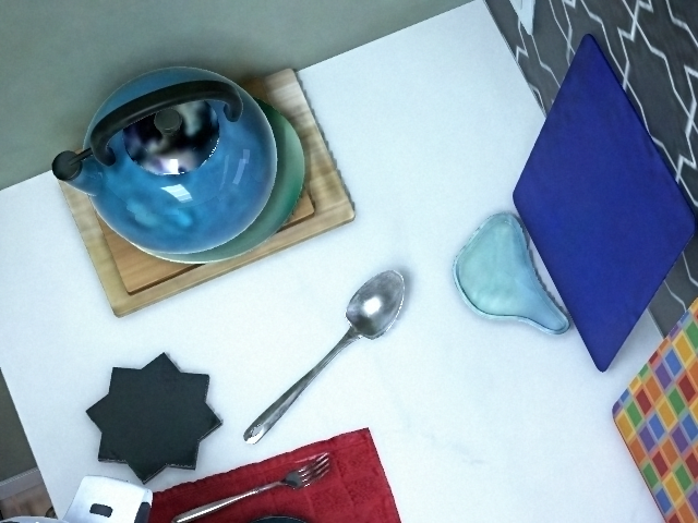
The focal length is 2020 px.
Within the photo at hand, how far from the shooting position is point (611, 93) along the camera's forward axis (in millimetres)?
1920

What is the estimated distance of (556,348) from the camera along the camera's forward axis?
2122mm

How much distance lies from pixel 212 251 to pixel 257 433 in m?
0.201

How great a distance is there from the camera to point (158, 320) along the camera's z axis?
215.6 centimetres

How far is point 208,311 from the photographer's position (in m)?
2.158

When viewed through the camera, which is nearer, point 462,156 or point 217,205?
point 217,205

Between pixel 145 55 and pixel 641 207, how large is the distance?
553mm

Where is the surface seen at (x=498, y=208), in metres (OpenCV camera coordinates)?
(0.163, -0.057, 2.189)

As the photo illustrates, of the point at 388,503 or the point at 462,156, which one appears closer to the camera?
the point at 388,503

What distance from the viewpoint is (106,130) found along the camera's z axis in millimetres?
1996

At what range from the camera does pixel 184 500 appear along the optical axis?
2072 millimetres

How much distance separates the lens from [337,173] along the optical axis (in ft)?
7.224

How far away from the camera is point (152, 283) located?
2.151 metres

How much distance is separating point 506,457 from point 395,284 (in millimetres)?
216

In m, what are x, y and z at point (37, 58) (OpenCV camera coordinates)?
(-0.314, -0.205, 2.037)

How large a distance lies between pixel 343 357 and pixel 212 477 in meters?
0.188

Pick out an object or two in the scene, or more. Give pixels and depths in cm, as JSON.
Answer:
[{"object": "teal teardrop-shaped slab", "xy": [483, 268], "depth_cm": 215.6}, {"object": "silver spoon", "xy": [368, 316], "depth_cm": 214.4}, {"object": "blue cutting board", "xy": [570, 201], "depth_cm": 206.0}, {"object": "black star-shaped slab", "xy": [159, 434], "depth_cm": 209.3}, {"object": "fork", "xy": [206, 509], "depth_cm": 205.9}, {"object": "blue kettle", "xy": [244, 153], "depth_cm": 207.3}]
